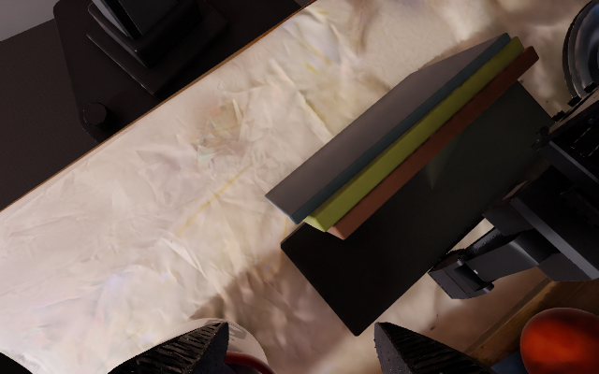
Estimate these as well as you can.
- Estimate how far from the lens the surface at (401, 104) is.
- About 11.1 inches.
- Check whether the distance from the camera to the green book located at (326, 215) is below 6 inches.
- no
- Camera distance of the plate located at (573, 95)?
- Close to 13.9 inches.
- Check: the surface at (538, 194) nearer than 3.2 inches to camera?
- no
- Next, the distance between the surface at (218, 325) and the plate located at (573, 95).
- It's about 15.8 inches.
